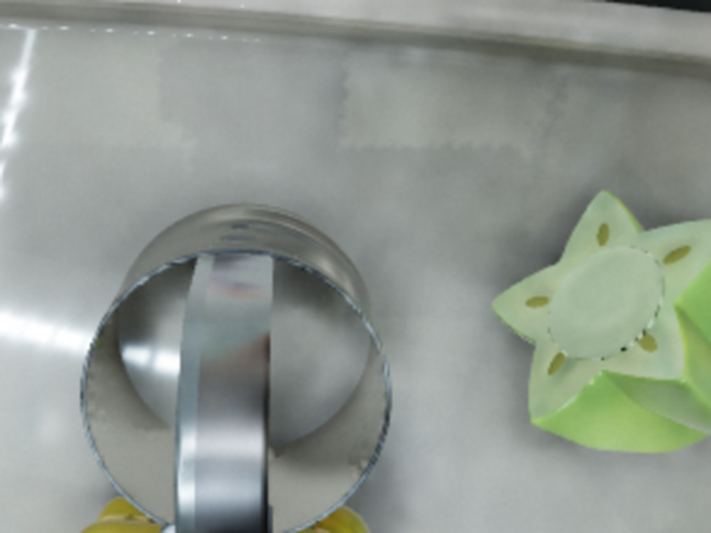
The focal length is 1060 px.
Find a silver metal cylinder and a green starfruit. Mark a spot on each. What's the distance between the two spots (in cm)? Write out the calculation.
Silver metal cylinder: at (244, 480), depth: about 14.3 cm
Green starfruit: at (668, 310), depth: about 18.0 cm
Offset in the image plane: about 7.3 cm
Depth offset = 18.0 - 14.3 = 3.7 cm
Total distance = sqrt(offset in the image plane^2 + depth offset^2) = sqrt(7.3^2 + 3.7^2) = 8.2 cm
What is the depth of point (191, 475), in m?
0.143
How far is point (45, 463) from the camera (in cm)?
22.3
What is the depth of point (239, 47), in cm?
20.9
